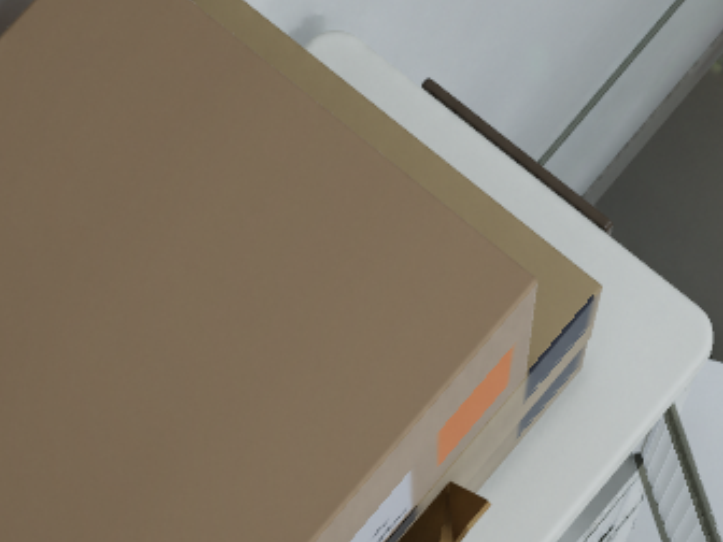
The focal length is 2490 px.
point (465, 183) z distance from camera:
1.213 m
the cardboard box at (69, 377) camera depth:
1.002 m
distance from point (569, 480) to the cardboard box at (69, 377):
0.450 m
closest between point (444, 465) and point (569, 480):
point (444, 465)
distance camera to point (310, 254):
1.011 m
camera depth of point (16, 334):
1.007 m
